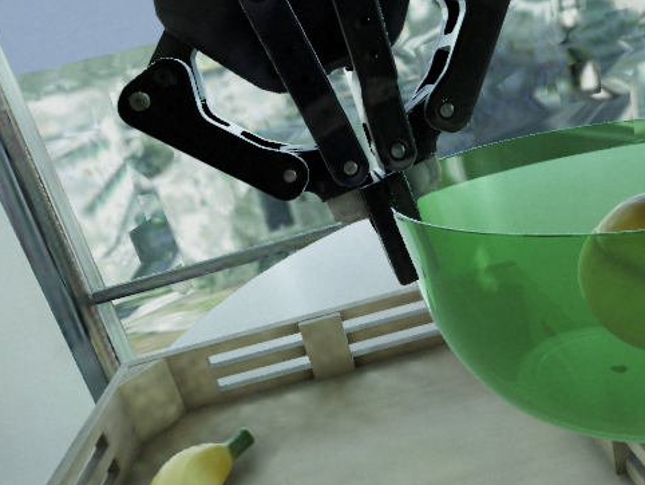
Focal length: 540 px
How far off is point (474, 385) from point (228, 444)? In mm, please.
160

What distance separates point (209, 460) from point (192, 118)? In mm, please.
228

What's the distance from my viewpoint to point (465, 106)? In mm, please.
159

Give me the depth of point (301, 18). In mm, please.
152

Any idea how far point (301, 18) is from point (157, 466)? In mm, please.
319

